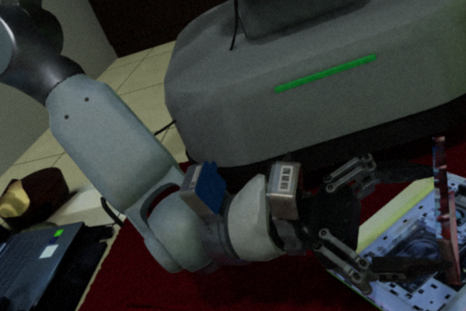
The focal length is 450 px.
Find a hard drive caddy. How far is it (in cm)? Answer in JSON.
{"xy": [444, 238], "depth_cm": 33.8}
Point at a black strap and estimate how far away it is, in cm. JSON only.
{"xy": [3, 306], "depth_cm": 81.0}
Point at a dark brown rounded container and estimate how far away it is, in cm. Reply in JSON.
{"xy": [17, 203], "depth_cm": 107.3}
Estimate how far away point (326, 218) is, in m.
0.44
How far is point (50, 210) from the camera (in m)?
1.11
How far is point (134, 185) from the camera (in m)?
0.55
